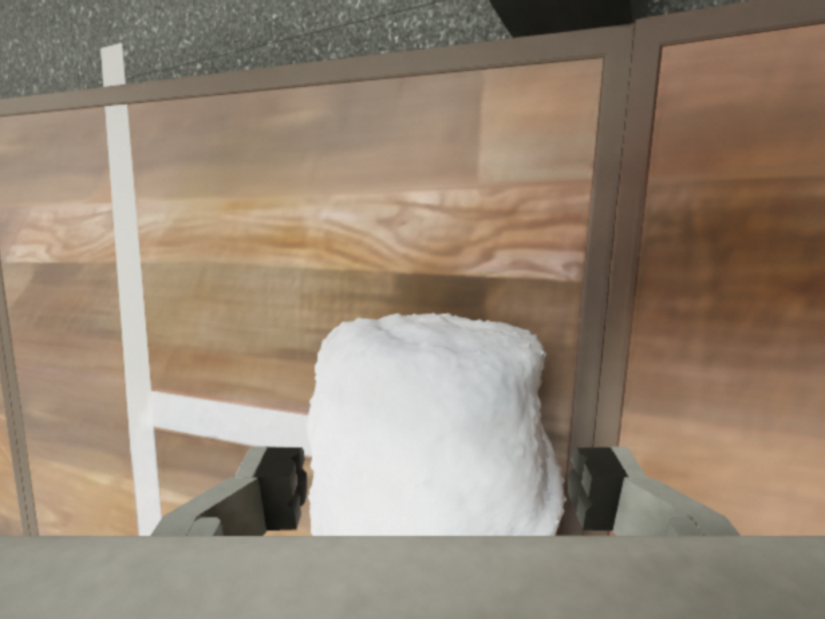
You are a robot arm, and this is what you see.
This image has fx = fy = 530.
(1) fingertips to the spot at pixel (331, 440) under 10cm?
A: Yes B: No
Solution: A: Yes
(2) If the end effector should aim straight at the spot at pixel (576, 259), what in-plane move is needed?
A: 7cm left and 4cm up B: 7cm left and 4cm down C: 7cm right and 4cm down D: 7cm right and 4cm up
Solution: D: 7cm right and 4cm up
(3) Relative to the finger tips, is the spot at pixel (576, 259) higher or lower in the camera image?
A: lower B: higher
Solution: B: higher
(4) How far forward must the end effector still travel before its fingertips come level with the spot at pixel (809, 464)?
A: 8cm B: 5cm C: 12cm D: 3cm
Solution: B: 5cm
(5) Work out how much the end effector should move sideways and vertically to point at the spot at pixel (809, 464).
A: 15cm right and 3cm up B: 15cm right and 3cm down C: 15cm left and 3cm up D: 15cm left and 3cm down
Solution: B: 15cm right and 3cm down
